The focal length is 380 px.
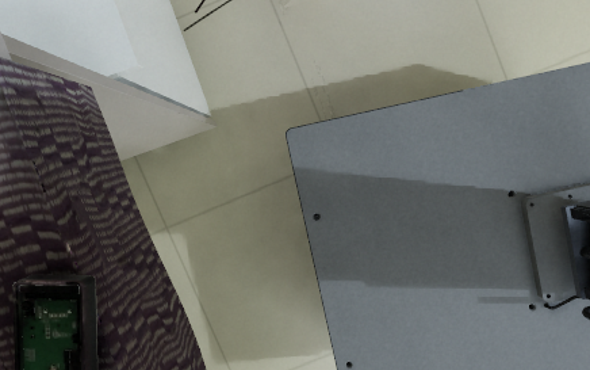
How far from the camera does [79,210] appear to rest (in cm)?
24.1

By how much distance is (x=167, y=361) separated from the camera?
0.891ft

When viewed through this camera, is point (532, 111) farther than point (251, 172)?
No

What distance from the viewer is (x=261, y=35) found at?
0.913 meters

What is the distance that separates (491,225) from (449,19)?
0.546 metres

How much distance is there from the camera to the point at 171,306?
0.997ft

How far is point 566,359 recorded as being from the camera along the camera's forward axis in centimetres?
61.7

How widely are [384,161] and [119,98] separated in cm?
38.5

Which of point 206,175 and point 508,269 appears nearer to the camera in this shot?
point 508,269

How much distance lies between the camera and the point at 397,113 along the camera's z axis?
1.956 feet

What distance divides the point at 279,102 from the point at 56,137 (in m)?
0.709

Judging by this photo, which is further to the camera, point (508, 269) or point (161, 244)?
point (161, 244)

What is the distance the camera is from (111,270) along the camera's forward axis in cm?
25.1

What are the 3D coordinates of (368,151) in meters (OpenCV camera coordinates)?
(0.118, -0.054, 0.602)

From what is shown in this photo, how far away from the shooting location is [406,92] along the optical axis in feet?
2.994

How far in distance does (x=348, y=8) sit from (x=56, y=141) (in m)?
0.816

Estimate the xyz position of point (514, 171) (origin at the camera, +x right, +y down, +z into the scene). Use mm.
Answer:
(349, -22, 597)

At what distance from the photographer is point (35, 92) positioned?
23.9 cm

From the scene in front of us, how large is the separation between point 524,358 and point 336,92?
647 mm

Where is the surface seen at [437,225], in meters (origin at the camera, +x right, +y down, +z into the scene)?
(0.229, 0.065, 0.607)

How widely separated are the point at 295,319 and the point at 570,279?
1.953 ft
